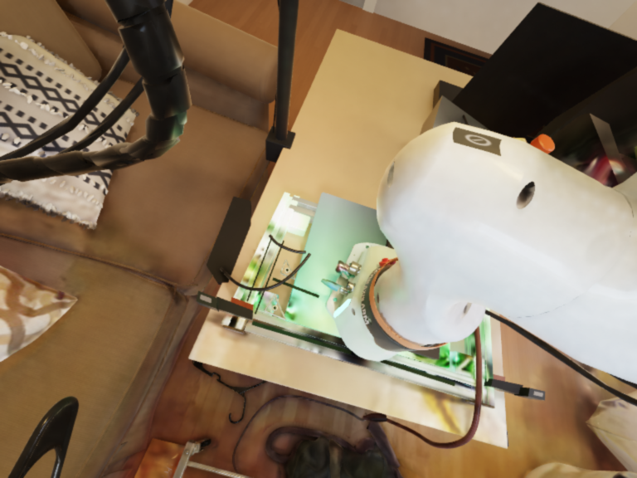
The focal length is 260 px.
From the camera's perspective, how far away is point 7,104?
646mm

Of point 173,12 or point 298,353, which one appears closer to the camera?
point 298,353

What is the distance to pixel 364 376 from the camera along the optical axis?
500 millimetres

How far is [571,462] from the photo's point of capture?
116.6cm

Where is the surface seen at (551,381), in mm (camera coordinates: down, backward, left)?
(715, -1310, -1174)

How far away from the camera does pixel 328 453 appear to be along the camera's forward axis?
0.964 metres

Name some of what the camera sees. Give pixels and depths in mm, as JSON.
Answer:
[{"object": "metallic clothes rack", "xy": [195, 446], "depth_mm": 890}, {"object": "black coat hanger", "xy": [46, 432], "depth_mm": 214}, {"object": "dark grey cloth", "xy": [364, 464], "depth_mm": 996}]

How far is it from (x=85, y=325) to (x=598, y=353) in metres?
0.970

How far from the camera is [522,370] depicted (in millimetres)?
1306

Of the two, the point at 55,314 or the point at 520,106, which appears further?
the point at 520,106

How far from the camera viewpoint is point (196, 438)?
38.36 inches

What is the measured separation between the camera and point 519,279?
6.07 inches

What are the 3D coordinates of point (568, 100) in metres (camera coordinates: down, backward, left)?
(-0.342, -0.645, -0.619)

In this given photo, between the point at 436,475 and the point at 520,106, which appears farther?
the point at 436,475

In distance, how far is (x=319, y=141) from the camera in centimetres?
73.6

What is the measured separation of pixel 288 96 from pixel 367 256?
406 mm

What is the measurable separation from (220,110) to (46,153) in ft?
1.953

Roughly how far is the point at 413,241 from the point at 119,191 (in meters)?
0.991
